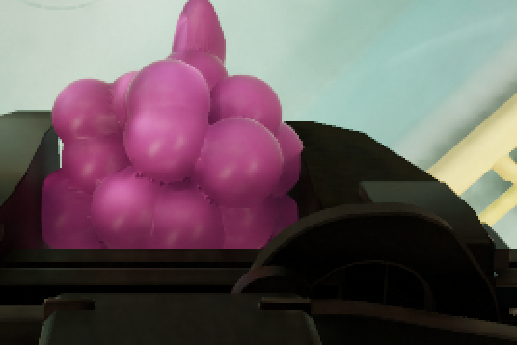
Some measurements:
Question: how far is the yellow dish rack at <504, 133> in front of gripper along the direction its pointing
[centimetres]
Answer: 3.9

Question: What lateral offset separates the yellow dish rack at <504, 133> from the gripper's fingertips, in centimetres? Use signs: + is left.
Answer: -7.5

